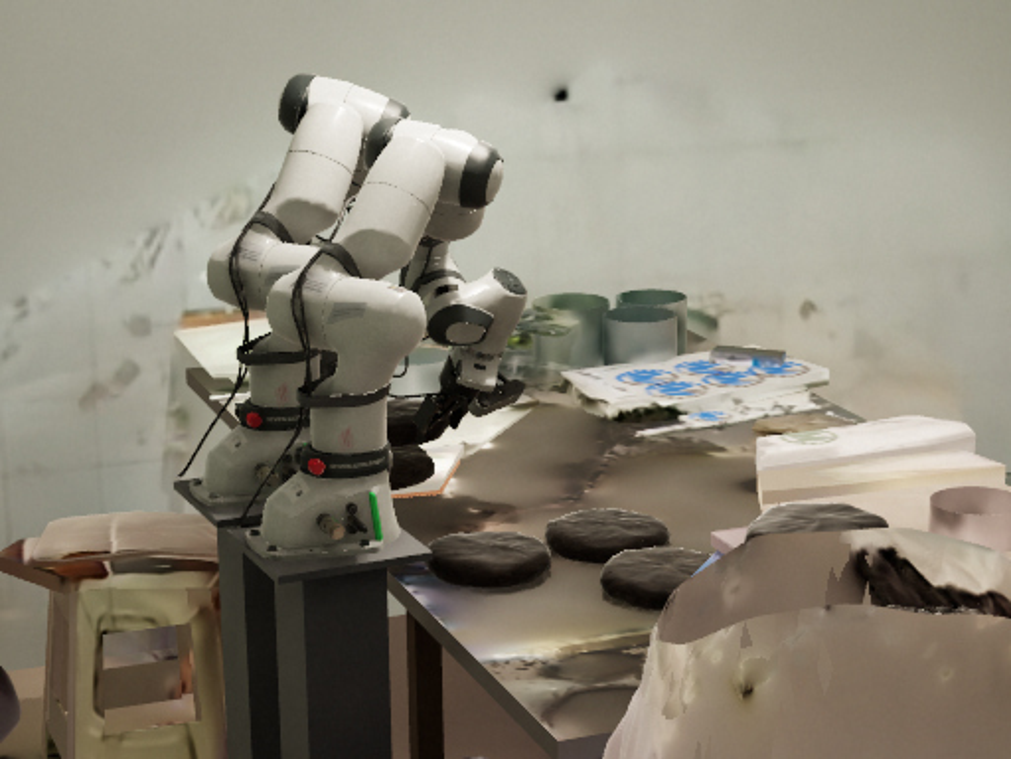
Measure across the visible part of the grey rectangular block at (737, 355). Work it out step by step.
True size ~ 16.4 cm
Opposite edges: (709, 353), (785, 359)
Apparent size = sqrt((785 - 709)**2 + (359 - 353)**2) = 76 px
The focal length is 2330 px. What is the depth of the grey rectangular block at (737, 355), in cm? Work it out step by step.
Distance = focal length * true size / apparent size = 2330 * 16.4 / 76 = 502.8 cm
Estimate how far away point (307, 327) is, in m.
3.33
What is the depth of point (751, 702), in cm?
249.6
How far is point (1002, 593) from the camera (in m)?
2.80
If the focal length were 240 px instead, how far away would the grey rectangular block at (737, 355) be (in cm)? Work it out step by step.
Distance = focal length * true size / apparent size = 240 * 16.4 / 76 = 51.8 cm
